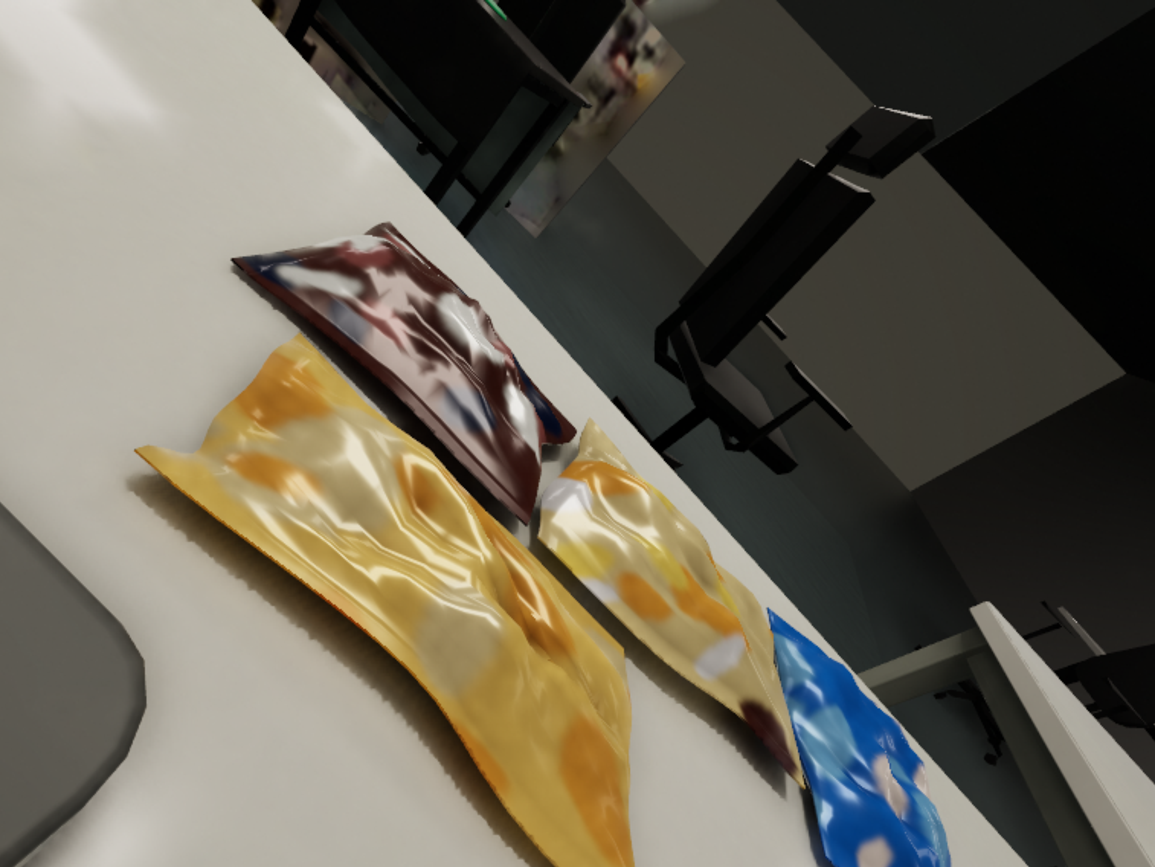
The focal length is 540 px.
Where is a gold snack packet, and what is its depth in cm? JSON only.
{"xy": [466, 589], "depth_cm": 10.1}
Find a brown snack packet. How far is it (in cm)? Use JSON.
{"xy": [403, 302], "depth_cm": 15.1}
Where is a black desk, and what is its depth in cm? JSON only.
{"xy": [499, 104], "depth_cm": 146.6}
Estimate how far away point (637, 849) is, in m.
0.109
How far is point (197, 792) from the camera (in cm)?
6.9
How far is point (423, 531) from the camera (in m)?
0.105
